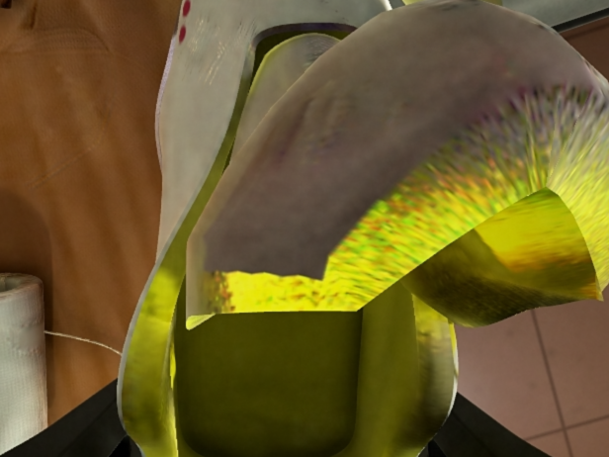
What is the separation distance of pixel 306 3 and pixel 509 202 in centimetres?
9.9

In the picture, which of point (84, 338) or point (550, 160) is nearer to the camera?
point (550, 160)

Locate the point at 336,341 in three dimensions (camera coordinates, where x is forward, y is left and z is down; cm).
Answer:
(15.2, -1.0, 3.5)

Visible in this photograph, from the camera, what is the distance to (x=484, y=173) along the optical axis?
0.028 m

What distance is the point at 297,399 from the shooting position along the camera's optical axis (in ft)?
0.490

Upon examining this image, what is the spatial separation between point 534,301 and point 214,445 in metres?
0.125

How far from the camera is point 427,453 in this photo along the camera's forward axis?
103 mm

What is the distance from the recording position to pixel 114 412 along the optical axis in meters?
0.090

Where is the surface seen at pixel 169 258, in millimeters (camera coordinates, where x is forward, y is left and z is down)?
(79, 22, 5)

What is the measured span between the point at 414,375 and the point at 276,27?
0.265 feet

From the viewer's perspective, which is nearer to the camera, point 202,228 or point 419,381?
point 202,228

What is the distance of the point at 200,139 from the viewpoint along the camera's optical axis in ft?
0.359

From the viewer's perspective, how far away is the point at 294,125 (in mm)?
38

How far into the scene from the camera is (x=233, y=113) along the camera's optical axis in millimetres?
104

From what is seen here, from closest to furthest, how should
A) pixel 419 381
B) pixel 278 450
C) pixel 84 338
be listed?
pixel 419 381 → pixel 278 450 → pixel 84 338

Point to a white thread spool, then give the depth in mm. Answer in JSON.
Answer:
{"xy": [10, 384], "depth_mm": 193}

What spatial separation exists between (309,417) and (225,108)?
0.321 feet

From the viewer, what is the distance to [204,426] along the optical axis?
0.149 m
